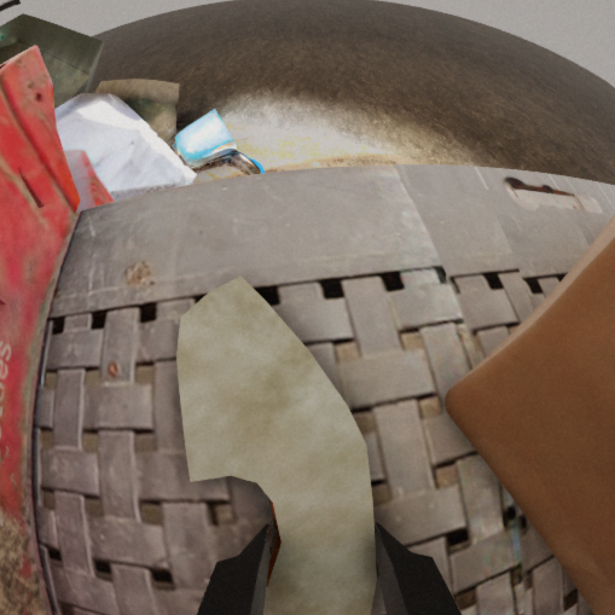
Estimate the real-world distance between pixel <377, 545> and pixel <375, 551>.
About 0.2 inches
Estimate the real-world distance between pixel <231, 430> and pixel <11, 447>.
About 5.0 inches
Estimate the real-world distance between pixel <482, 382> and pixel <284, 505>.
About 3.3 inches
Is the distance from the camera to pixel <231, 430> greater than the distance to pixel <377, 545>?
Yes
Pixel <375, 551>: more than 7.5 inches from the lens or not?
No
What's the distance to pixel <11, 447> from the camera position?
About 4.0 inches
